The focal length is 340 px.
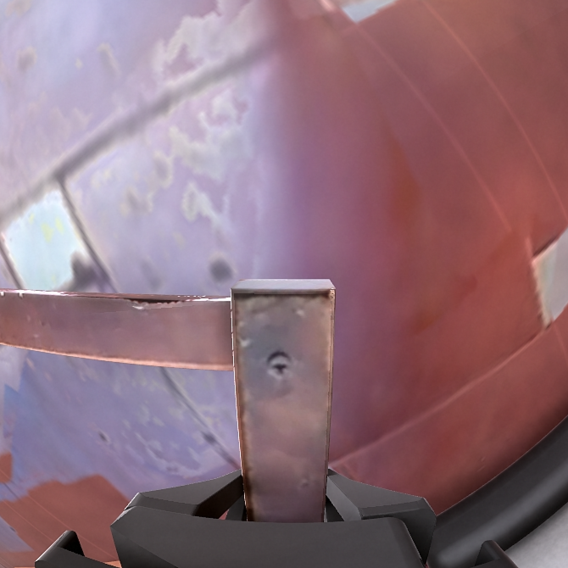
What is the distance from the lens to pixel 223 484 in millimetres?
99

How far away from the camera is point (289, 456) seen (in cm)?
11.7

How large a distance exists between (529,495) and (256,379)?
262 mm

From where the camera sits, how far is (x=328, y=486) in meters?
0.116

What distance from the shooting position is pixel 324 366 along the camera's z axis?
111 mm

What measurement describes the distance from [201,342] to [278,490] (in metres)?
0.068

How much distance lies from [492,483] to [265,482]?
23.7 cm

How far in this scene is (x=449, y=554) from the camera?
0.616ft

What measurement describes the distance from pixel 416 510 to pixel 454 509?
9.54 inches

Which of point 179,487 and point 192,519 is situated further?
point 179,487

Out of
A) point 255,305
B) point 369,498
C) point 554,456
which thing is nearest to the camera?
point 369,498

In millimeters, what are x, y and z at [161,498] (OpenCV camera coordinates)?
(-33, 57, 73)

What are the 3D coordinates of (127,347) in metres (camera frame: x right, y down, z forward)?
(-0.062, 0.025, 0.123)

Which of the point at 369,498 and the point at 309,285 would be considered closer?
the point at 369,498

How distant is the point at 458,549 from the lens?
187mm

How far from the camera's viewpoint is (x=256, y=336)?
11.0cm

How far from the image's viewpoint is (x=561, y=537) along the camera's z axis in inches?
5.51

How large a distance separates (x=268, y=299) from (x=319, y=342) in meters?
0.022

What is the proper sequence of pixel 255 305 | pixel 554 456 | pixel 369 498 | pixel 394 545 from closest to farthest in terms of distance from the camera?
pixel 394 545, pixel 369 498, pixel 255 305, pixel 554 456

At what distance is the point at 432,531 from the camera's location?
0.066 meters

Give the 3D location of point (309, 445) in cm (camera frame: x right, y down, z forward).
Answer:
(0.9, 6.0, 11.6)

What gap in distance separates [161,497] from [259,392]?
0.050m

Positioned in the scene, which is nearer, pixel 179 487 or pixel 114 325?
pixel 179 487
